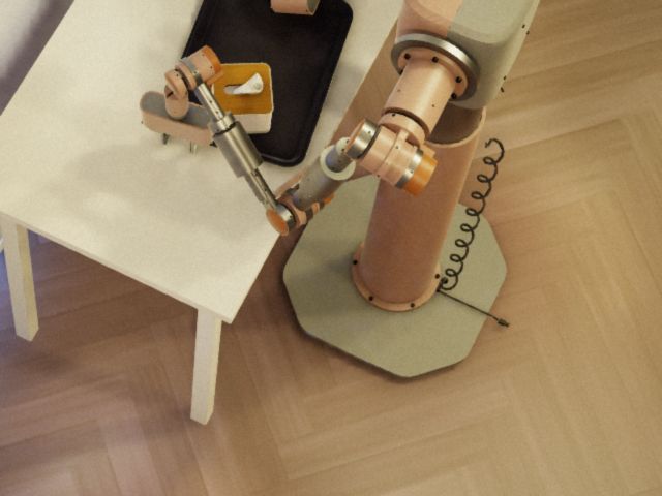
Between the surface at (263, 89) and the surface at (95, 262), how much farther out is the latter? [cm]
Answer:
approx. 77 cm
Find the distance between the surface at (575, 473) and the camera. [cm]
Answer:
approx. 450 cm
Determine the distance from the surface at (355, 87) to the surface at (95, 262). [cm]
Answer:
approx. 96 cm
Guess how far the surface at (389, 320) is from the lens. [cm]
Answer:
approx. 459 cm
